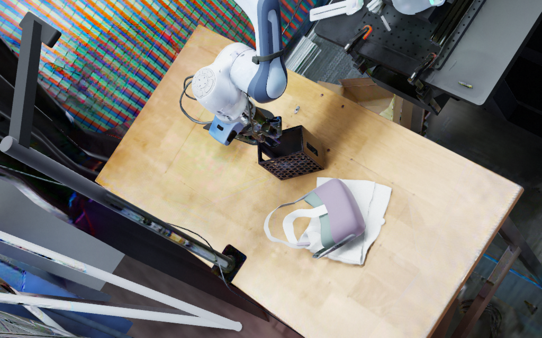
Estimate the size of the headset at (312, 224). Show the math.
Physical span ≈ 22.1 cm
Edge pixels: (279, 242), (356, 202)
Span in pixels = sqrt((356 - 279)^2 + (242 - 202)^2) = 87 px
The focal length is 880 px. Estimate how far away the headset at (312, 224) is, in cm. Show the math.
Depth = focal length * physical span / span in pixels = 880 * 22.1 / 87 = 223.5 cm
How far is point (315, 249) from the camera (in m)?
2.270
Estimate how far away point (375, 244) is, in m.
2.225
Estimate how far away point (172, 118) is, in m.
2.703
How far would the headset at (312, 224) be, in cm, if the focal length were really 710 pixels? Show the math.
Depth = focal length * physical span / span in pixels = 710 * 22.1 / 87 = 180.4 cm
